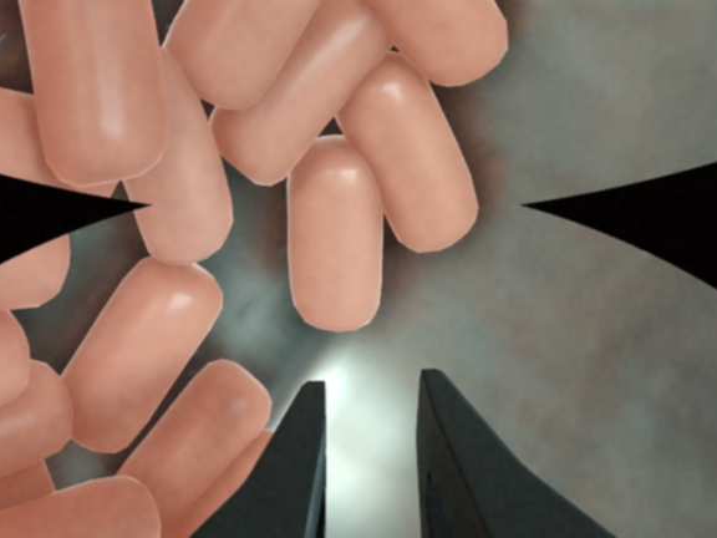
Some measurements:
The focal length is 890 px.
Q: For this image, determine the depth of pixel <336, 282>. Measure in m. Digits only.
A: 0.175
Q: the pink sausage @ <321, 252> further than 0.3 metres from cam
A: Nope
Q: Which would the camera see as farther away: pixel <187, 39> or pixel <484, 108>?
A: pixel <484, 108>
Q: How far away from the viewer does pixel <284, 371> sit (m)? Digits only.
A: 0.203
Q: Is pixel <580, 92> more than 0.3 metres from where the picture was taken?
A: Nope
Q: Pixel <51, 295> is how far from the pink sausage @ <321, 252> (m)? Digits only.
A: 0.052
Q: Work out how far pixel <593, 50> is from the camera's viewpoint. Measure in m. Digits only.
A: 0.158
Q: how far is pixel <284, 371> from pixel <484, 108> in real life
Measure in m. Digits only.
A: 0.074
